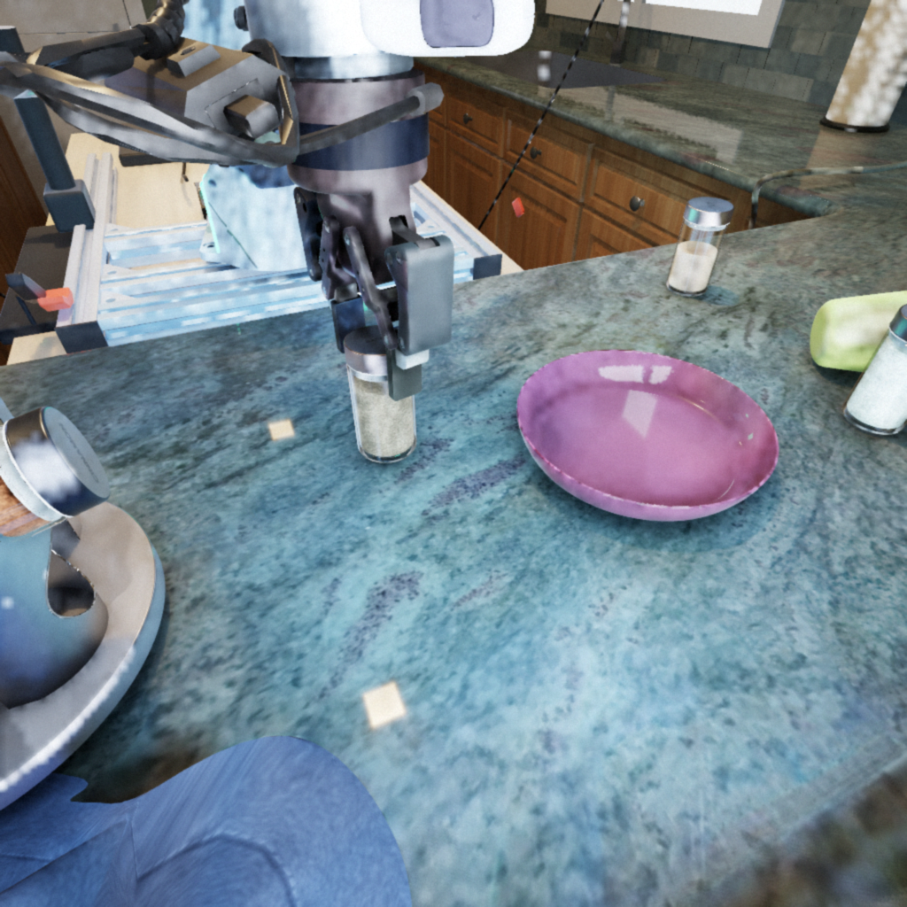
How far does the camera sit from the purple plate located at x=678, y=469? ~40.7 centimetres
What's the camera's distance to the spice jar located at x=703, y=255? ~58.5 centimetres
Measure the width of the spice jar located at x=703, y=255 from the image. ~4.4 centimetres
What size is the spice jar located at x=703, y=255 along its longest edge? ~7.2 centimetres
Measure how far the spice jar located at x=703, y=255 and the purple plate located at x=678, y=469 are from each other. ~29.6 centimetres
